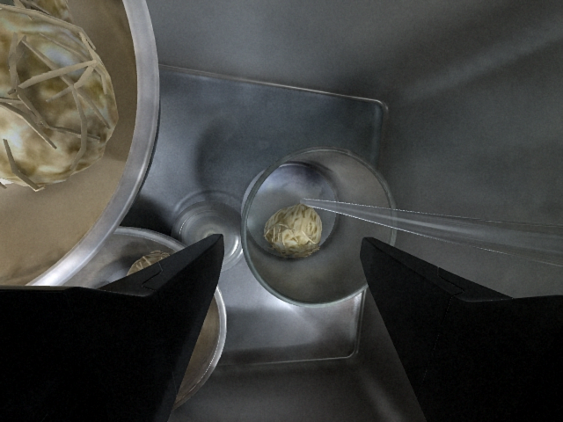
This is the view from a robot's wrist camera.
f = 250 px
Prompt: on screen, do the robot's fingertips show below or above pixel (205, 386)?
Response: Above

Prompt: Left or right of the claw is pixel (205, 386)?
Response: Left

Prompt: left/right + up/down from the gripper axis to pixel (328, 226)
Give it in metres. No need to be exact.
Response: Right by 0.07 m; down by 0.11 m

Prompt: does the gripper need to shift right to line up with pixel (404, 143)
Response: Yep

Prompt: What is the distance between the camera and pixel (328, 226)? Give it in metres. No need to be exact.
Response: 0.40 m

